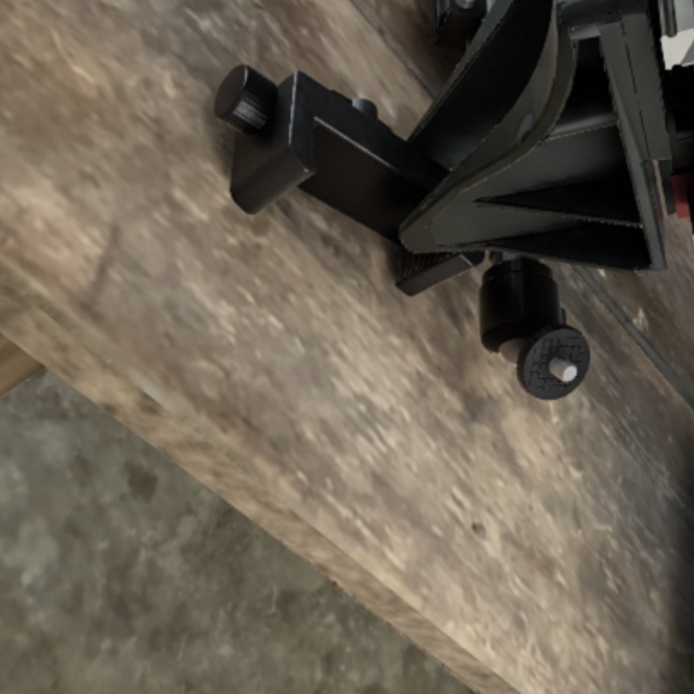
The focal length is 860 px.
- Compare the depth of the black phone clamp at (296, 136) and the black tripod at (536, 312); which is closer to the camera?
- The black phone clamp
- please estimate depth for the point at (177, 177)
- 243 millimeters
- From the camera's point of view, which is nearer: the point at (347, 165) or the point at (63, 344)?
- The point at (63, 344)
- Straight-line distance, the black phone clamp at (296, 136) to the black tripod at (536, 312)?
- 101 millimeters
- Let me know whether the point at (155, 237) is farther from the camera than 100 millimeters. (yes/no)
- Yes
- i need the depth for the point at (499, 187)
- 243 millimeters
